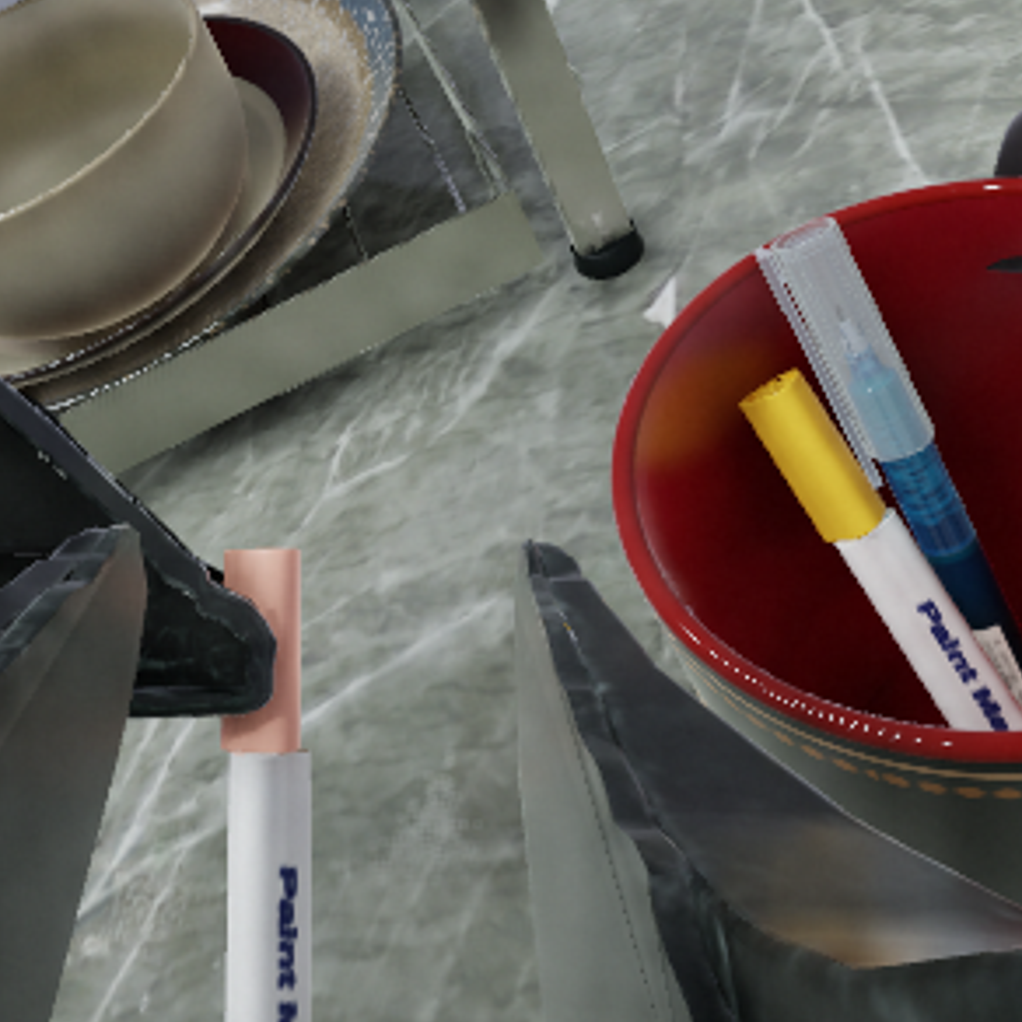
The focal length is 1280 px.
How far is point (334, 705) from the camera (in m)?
0.354
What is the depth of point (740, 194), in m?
0.435
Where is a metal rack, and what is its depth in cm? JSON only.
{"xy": [134, 404], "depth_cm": 42.0}
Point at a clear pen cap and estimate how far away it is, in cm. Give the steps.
Location: (810, 264)
Endpoints: (791, 229), (905, 458)
Size in pixels = sqrt((905 - 791)^2 + (458 - 229)^2) = 256 px
Physical size ≈ 4.5 cm
Depth = focal length * physical size / size in pixels = 1280 * 4.5 / 256 = 22.5 cm
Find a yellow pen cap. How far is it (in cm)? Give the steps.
Location: (817, 442)
Endpoints: (766, 384), (862, 534)
Size in pixels = sqrt((862 - 766)^2 + (534 - 384)^2) = 178 px
Physical size ≈ 3.1 cm
Depth = focal length * physical size / size in pixels = 1280 * 3.1 / 178 = 22.3 cm
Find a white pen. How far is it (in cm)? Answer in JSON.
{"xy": [918, 621], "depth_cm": 22.9}
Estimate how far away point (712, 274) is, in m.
0.413
